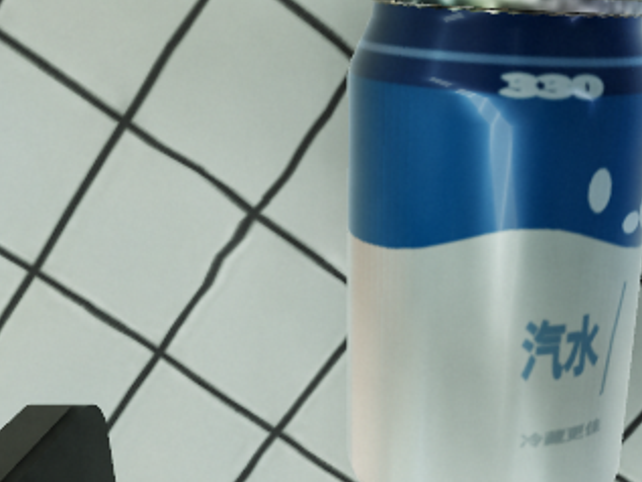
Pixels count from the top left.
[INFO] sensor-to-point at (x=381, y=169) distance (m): 0.179
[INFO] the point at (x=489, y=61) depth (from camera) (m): 0.164
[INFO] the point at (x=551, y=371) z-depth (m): 0.177
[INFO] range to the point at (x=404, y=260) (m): 0.179
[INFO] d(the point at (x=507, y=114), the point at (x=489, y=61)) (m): 0.009
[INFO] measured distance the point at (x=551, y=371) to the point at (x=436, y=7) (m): 0.070
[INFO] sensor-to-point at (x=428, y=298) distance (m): 0.178
